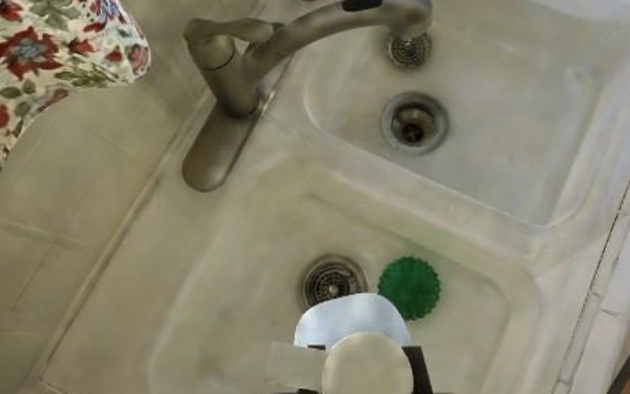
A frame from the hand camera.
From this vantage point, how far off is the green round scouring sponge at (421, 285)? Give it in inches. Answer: 32.5 inches
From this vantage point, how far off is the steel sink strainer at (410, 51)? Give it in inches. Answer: 37.3 inches
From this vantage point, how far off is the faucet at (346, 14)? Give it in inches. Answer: 21.5 inches
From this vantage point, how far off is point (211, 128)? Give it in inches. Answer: 28.9 inches
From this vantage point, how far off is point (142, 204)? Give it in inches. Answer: 28.7 inches
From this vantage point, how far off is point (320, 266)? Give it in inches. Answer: 35.7 inches
